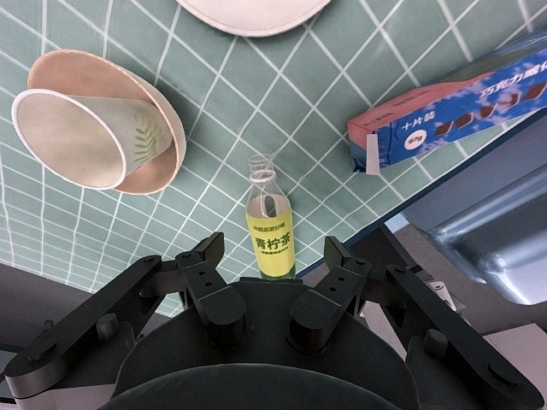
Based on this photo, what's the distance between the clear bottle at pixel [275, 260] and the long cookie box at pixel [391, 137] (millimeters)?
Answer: 185mm
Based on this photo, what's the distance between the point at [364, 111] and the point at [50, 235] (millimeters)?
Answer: 533mm
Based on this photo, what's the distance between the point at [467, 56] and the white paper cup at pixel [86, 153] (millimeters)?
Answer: 361mm
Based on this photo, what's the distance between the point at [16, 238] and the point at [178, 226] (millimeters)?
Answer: 312mm
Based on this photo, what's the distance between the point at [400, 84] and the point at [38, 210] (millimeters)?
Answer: 528mm
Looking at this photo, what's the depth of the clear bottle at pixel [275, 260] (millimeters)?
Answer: 229mm
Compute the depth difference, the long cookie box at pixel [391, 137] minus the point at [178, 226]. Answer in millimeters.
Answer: -140mm
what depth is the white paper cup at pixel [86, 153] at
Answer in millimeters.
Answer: 155mm
